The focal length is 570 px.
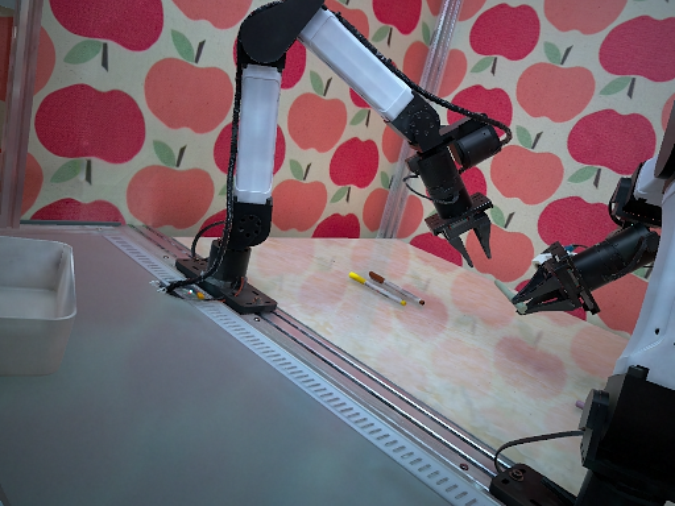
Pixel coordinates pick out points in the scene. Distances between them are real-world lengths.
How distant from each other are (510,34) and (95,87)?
0.991m

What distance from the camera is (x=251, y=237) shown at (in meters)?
0.844

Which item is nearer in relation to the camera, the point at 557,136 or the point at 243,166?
the point at 243,166

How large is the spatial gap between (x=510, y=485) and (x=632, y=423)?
0.134 m

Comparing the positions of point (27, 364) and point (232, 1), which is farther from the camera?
point (232, 1)

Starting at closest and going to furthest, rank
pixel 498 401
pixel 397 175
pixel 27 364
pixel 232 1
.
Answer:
pixel 27 364, pixel 498 401, pixel 232 1, pixel 397 175

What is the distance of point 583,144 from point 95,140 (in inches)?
40.78

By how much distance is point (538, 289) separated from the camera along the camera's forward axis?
0.810 m

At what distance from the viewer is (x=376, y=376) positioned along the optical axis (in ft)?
2.417

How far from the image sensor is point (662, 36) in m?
1.201

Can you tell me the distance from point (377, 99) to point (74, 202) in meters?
0.583

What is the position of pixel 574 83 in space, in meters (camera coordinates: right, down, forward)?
(0.548, -0.393, 1.319)

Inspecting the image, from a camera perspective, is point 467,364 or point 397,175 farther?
point 397,175

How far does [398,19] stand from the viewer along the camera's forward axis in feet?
4.608

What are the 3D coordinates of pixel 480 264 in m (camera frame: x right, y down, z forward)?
(0.370, 0.029, 1.473)

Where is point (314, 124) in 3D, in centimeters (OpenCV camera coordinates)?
(-5.4, -30.1, 133.4)

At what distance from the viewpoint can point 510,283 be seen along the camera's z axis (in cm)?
141.5

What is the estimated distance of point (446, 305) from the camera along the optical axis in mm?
1110

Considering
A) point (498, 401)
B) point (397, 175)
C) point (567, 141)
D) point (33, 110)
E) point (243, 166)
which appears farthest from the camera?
point (397, 175)

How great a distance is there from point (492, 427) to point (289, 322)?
1.060 feet

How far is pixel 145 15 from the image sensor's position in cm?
98.7

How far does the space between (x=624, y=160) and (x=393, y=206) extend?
605mm

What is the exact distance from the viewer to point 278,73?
0.795 m
